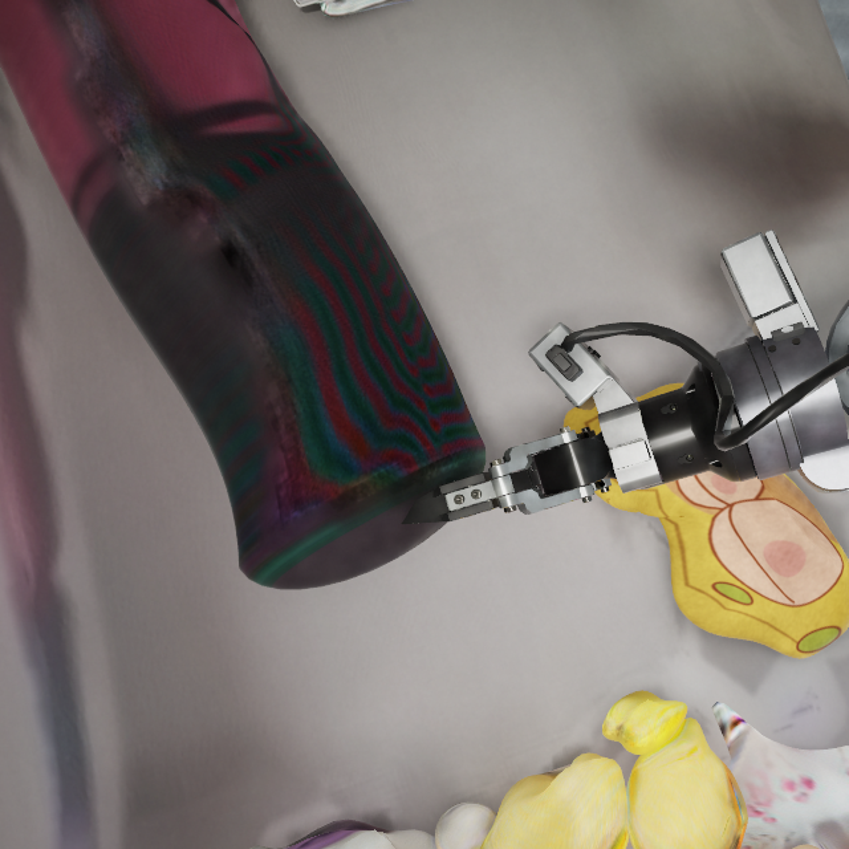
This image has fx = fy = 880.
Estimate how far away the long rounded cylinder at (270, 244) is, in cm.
55.2
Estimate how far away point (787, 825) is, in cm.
54.4
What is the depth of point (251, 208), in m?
0.506
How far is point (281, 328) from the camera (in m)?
0.498
